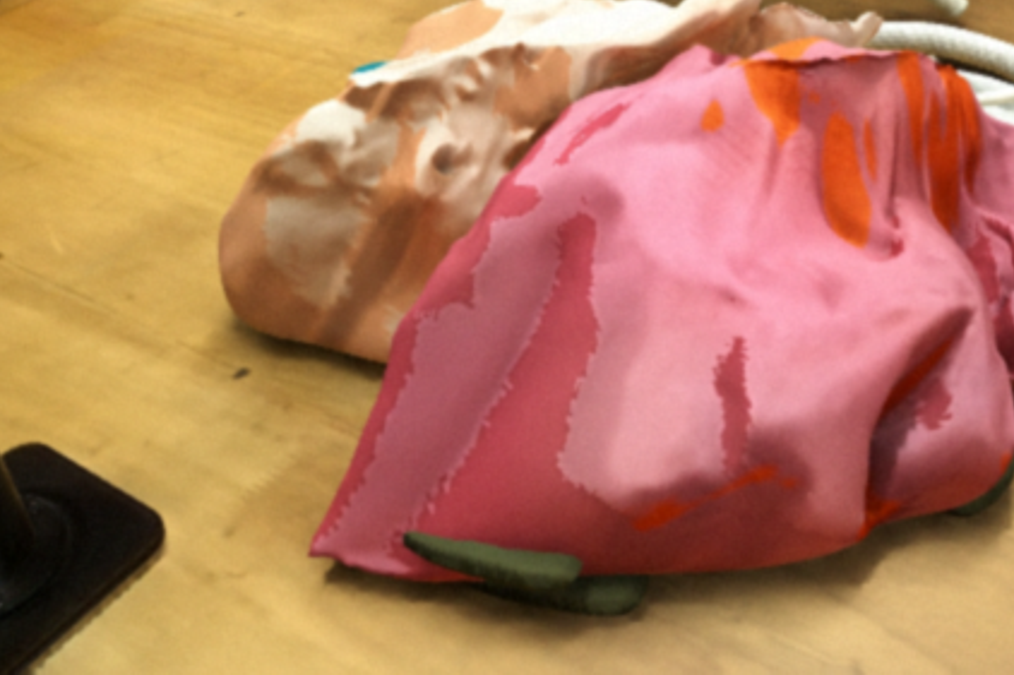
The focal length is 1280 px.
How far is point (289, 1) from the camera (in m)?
0.749
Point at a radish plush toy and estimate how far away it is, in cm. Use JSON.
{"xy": [539, 582], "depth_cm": 34.9}
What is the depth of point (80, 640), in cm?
37.7
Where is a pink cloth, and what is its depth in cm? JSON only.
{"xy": [777, 404], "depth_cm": 34.0}
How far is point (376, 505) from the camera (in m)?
0.373
